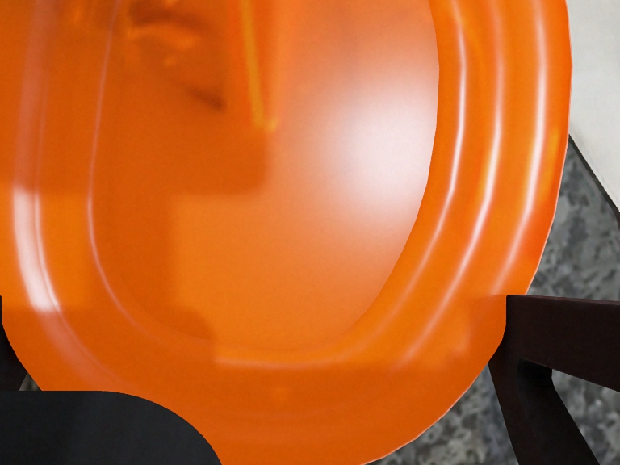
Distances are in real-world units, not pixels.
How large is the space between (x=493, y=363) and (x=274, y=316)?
4.1 cm

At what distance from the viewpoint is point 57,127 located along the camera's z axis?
10.1 cm

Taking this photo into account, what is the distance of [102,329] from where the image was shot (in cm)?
10.2

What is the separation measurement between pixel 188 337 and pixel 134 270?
0.01 meters

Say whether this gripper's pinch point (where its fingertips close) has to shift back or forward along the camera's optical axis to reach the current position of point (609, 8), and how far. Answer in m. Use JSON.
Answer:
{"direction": "forward", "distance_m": 0.128}

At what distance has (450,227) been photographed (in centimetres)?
10.0

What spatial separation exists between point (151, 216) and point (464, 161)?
0.180 ft

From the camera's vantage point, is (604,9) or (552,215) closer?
(552,215)

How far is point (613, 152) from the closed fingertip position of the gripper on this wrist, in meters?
0.19

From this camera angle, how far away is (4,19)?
3.83 inches

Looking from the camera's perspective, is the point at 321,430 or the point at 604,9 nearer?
the point at 321,430

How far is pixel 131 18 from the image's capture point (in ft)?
0.33

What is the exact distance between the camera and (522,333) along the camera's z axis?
0.09 metres

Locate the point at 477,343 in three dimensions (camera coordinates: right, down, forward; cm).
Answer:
(2.9, 1.9, 10.0)

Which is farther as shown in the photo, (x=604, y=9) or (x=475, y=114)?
(x=604, y=9)

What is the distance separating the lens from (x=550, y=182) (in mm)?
99

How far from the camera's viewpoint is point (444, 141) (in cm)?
10.0

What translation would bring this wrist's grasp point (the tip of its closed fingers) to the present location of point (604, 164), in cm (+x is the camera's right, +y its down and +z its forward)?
(13.0, -4.6, 13.1)

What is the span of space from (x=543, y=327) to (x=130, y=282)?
68 mm

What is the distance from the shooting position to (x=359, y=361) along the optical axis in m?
0.10

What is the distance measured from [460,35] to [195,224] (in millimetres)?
55

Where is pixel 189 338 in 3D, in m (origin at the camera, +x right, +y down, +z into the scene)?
(-0.021, 0.019, 0.102)

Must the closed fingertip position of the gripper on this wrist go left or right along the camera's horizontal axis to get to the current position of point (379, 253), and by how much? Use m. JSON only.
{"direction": "right", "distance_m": 0.022}

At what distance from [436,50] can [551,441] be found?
0.07m

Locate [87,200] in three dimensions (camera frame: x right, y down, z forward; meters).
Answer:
(-0.038, -0.005, 0.100)
